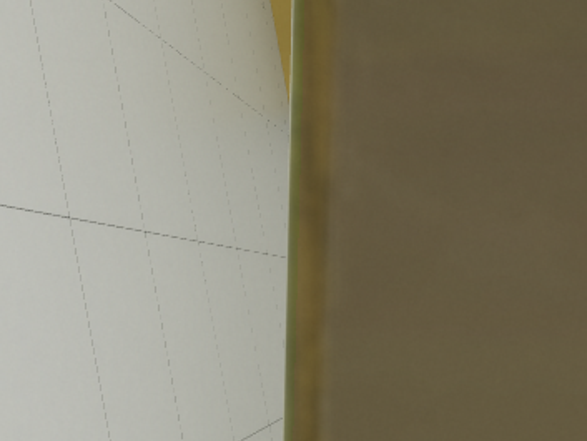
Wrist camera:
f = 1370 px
How far away from the viewer does the spot at (471,396) sit? -> Around 32 mm.
what is distance of the spot at (391,67) to the camera -> Around 29 mm.
Find the distance between the spot at (381,148) and the camera. -> Around 30 mm.
How far does the spot at (331,411) sit from the spot at (313,285)? -> Around 3 mm.
i need the depth for the spot at (388,318) -> Around 32 mm.
If you stretched a string from the spot at (471,396) straight to the spot at (381,148), how long would it be? -> Around 7 mm.
What's the z-distance of the spot at (483,428) from the camera? -> Around 33 mm.
